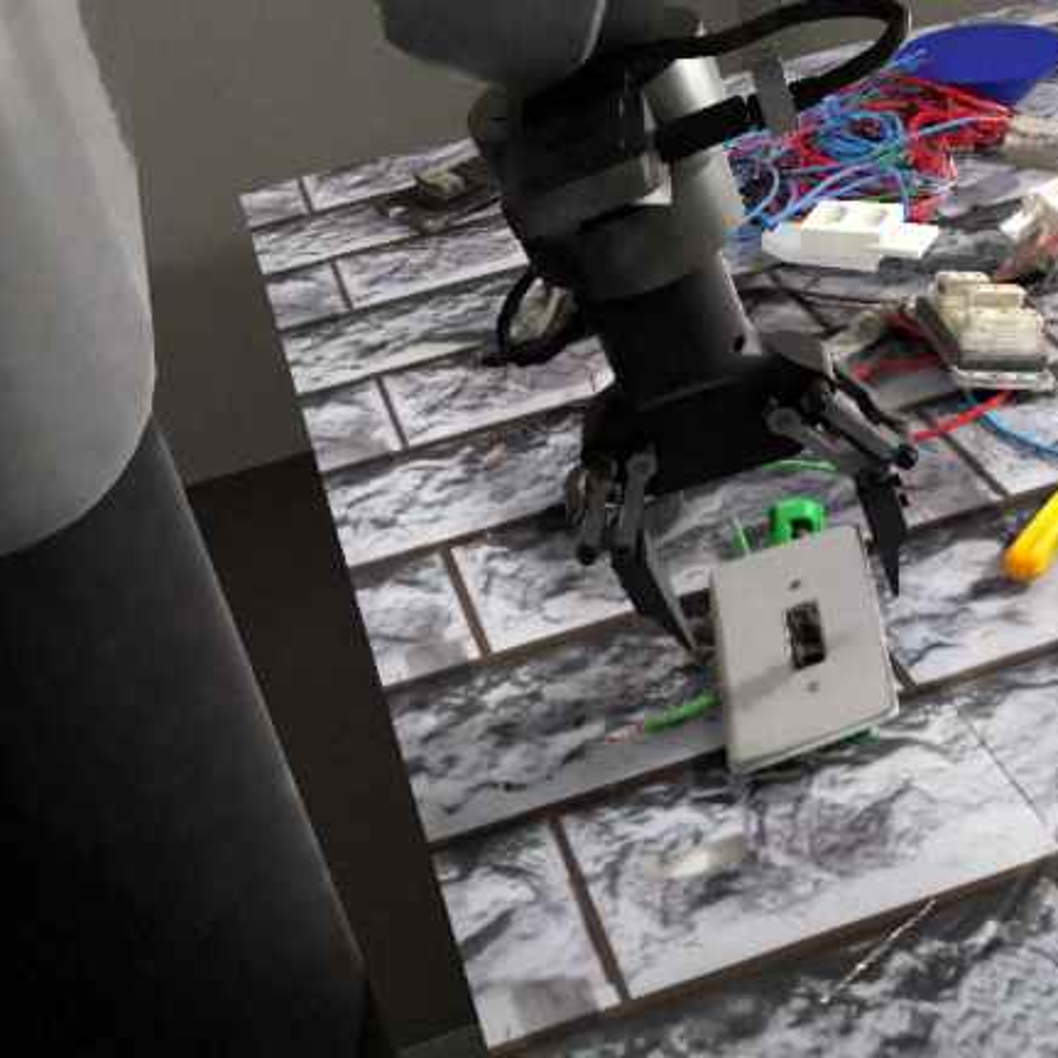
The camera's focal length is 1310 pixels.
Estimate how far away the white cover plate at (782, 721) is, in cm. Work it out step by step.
Actual size ≈ 6.8 cm
Edge pixels: (717, 665), (883, 629)
Size in pixels = sqrt((883 - 717)^2 + (665 - 629)^2) = 170 px
Distance = focal length * actual size / size in pixels = 1310 * 6.8 / 170 = 52.4 cm
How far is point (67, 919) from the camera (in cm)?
34.4
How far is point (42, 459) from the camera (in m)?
0.230
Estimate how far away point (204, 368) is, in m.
2.035
